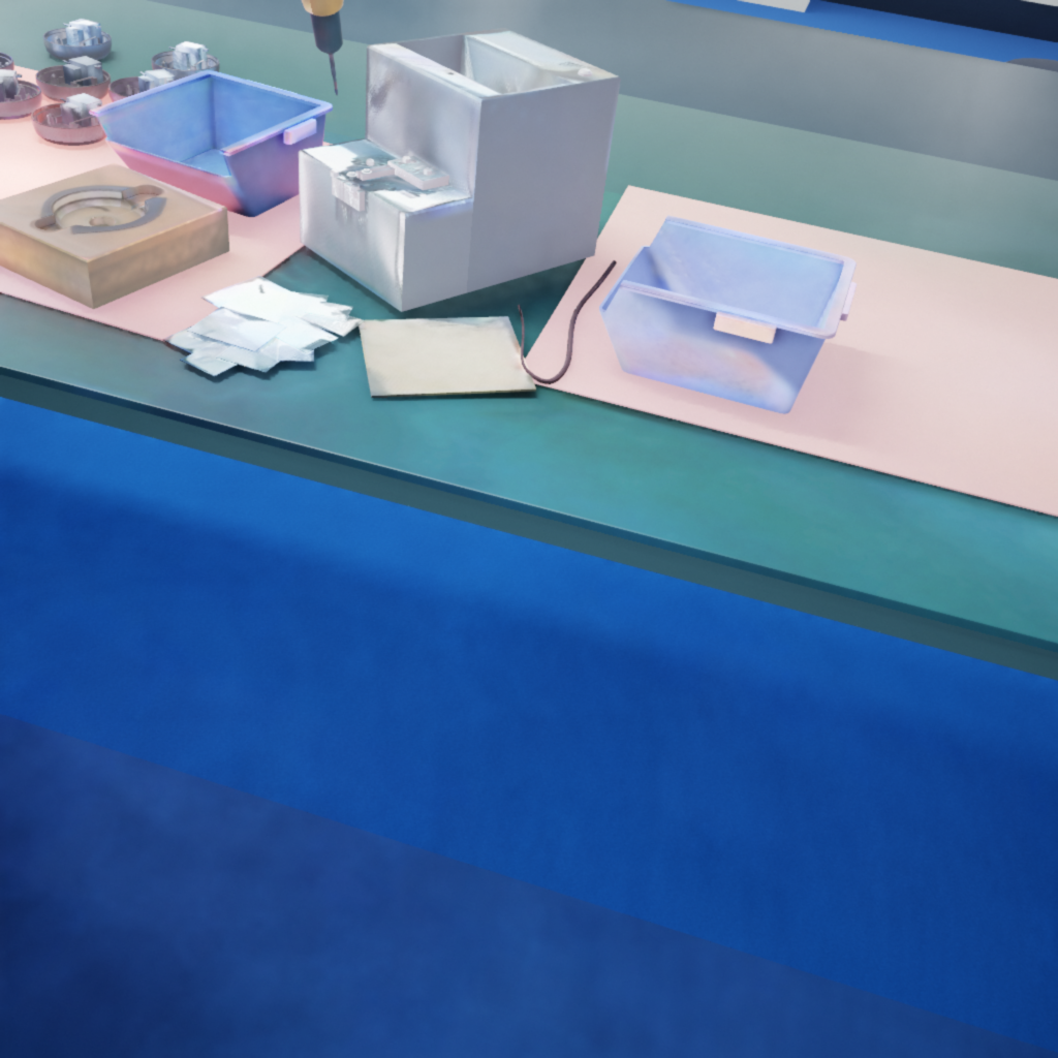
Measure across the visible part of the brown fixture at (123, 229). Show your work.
True span ≈ 14.6 cm
Opposite edges: (5, 267), (211, 201)
Apparent span = √((211 - 5)² + (267 - 201)²) = 216 px
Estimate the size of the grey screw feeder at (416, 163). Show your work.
True span ≈ 21.5 cm
Opposite edges: (310, 148), (604, 192)
Apparent span = √((604 - 310)² + (192 - 148)²) = 297 px
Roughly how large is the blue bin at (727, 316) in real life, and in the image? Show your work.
True span ≈ 13.4 cm
Opposite edges: (615, 283), (827, 338)
Apparent span = √((827 - 615)² + (338 - 283)²) = 219 px
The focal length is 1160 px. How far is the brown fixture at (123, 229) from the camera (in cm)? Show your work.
Distance = focal length × true span / apparent span = 1160 × 14.6 / 216 = 78.4 cm
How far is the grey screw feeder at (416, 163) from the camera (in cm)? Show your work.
Distance = focal length × true span / apparent span = 1160 × 21.5 / 297 = 84.0 cm
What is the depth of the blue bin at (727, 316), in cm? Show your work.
Distance = focal length × true span / apparent span = 1160 × 13.4 / 219 = 71.0 cm
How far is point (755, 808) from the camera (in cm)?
151.4
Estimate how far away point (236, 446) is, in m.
0.692
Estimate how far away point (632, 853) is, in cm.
143.6
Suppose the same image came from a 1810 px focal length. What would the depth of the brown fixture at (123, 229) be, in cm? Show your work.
Distance = focal length × true span / apparent span = 1810 × 14.6 / 216 = 122.3 cm
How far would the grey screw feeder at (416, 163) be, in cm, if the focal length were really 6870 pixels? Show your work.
Distance = focal length × true span / apparent span = 6870 × 21.5 / 297 = 497.3 cm
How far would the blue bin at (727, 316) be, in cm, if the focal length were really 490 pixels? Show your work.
Distance = focal length × true span / apparent span = 490 × 13.4 / 219 = 30.0 cm
